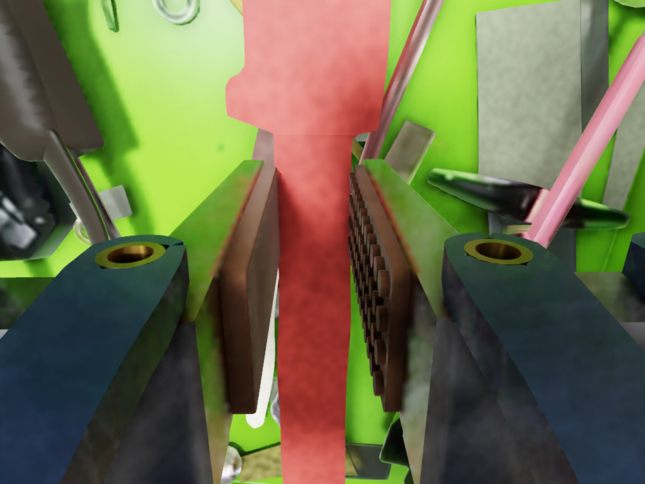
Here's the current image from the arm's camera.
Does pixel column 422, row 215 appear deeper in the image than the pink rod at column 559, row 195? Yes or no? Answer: No
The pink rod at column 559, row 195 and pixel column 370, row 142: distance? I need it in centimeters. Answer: I get 5.1 cm.
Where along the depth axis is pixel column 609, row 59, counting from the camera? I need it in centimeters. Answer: It's roughly 13.6 cm from the lens.
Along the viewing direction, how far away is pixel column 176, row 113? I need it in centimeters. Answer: It's 14.0 cm away.
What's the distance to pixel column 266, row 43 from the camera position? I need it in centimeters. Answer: The depth is 9.0 cm.
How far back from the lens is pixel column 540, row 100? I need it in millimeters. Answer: 139 mm, roughly.
